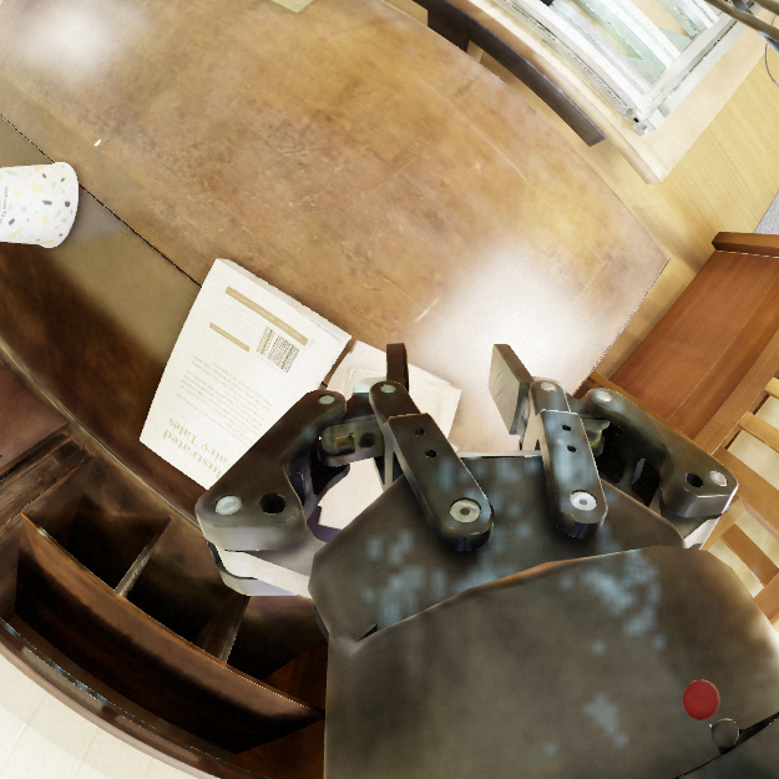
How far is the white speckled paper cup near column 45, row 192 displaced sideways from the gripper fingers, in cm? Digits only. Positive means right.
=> -33.6
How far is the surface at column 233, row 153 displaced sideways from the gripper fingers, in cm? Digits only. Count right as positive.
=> -15.7
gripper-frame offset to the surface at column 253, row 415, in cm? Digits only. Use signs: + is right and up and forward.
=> (-13.7, -10.6, 13.1)
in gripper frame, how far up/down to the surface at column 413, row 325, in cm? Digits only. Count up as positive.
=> -4.4
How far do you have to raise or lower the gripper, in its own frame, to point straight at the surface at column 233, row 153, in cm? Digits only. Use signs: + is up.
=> 11.3
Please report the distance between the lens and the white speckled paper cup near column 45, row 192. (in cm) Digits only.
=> 24.7
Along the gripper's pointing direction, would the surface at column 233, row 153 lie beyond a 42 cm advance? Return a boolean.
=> false
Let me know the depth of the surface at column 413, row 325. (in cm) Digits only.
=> 34.7
